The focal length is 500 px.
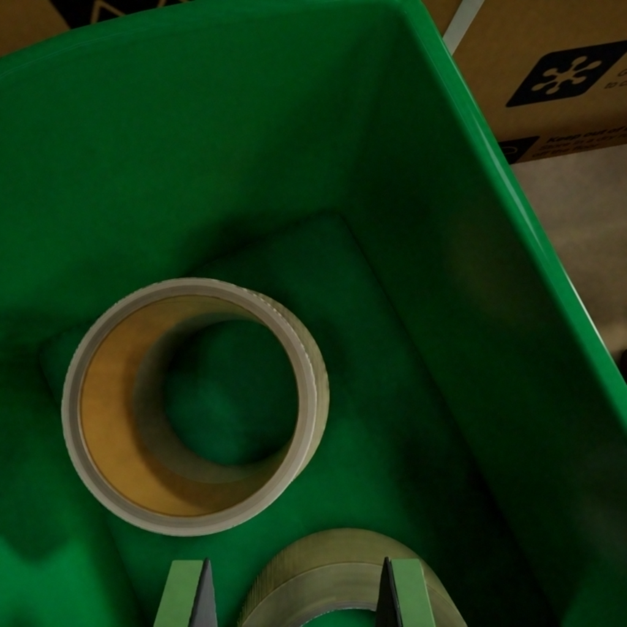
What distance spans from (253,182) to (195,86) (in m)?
0.06

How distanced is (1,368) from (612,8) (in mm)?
353

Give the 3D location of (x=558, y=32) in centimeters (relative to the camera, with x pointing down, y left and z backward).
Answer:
(-15.0, -13.1, -26.8)

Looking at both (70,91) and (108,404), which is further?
(108,404)

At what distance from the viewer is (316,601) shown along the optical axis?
0.21 meters

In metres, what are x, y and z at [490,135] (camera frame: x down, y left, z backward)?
(-0.050, -0.049, -0.139)

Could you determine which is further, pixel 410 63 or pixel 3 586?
pixel 3 586

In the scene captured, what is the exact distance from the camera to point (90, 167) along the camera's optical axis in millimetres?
181

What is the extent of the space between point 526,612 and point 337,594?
0.370 ft

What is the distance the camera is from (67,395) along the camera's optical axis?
0.17 metres

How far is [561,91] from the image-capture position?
0.34m

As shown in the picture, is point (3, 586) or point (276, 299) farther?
point (276, 299)

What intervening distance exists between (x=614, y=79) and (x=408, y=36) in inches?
10.37

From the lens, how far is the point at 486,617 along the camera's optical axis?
0.26 m

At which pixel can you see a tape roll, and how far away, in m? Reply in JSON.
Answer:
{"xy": [90, 394], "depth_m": 0.177}

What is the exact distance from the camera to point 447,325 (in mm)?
209

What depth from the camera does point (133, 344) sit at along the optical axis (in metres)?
0.20

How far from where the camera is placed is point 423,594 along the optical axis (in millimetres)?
110
